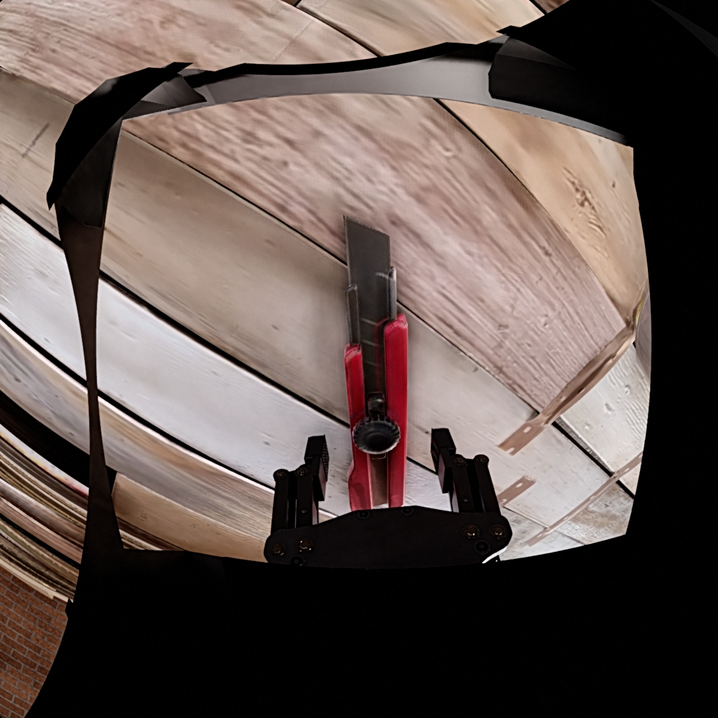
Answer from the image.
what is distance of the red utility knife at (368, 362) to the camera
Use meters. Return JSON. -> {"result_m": 0.158}
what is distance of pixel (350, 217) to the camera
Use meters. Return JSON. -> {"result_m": 0.129}
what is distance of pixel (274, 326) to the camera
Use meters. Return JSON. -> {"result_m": 0.153}
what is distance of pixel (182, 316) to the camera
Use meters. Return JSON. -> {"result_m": 0.151}
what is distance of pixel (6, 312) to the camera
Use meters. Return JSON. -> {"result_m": 0.144}
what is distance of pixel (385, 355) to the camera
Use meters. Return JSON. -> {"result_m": 0.152}
